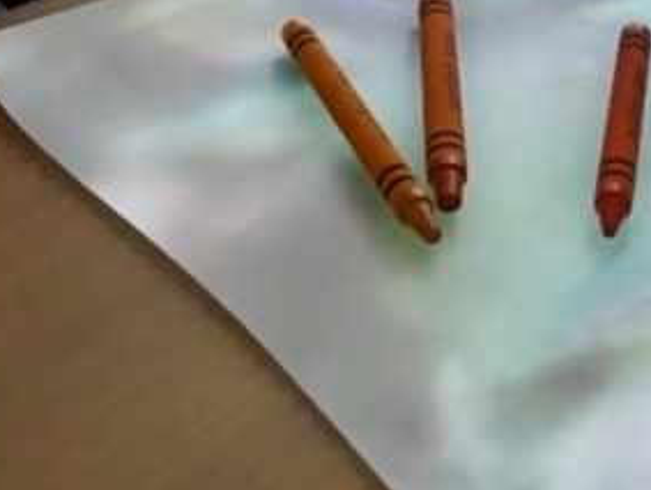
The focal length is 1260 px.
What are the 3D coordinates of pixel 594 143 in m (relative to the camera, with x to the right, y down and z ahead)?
(0.060, -0.023, 0.278)

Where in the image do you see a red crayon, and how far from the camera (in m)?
[615,173], 0.255 m

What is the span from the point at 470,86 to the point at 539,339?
90 millimetres

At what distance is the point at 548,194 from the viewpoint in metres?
0.26

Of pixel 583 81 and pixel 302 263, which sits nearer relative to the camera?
pixel 302 263

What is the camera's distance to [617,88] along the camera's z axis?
0.926 ft

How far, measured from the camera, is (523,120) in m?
0.29

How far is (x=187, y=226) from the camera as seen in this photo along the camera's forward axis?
0.26 m

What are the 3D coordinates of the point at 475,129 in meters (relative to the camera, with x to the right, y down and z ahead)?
(0.034, -0.026, 0.285)

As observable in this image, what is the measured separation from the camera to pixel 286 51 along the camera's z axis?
0.32 metres

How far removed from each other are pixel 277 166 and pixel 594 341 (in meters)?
0.09

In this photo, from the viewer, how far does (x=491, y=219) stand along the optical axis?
0.848 ft

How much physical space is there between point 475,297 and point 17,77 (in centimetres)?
13.0

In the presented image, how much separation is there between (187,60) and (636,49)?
11.0 cm

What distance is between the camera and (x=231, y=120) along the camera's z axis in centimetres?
29.1

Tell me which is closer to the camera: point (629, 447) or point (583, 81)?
point (629, 447)

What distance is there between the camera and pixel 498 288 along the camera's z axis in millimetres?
242

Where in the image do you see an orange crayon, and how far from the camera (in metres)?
[396, 173], 0.258 metres

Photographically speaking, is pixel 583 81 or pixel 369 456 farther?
pixel 583 81
